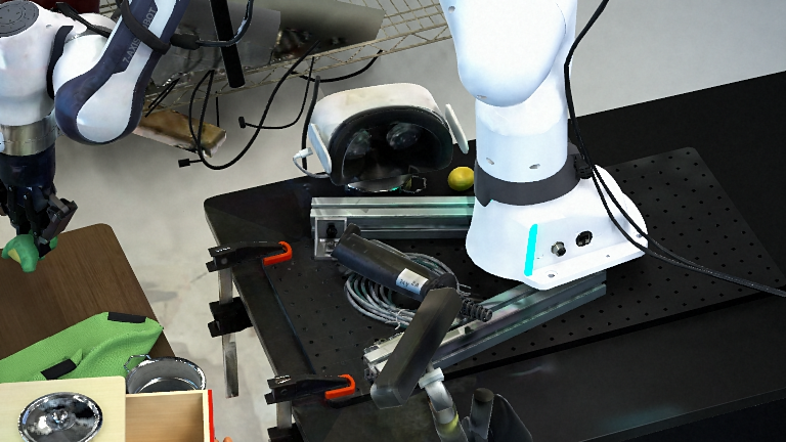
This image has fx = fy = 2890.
the headset seen at (406, 115) longest visible dimension (feet) = 0.6
width of the headset seen at (406, 115) (feet) = 0.4
